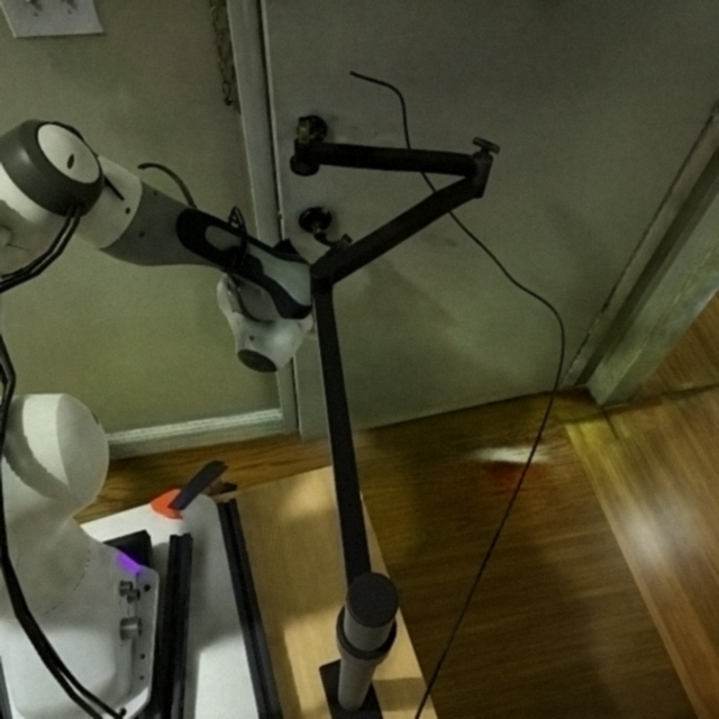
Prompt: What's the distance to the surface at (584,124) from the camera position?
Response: around 3.8 ft

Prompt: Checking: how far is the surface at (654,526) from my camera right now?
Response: around 5.9 ft

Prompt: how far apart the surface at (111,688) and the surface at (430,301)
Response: around 3.6 ft

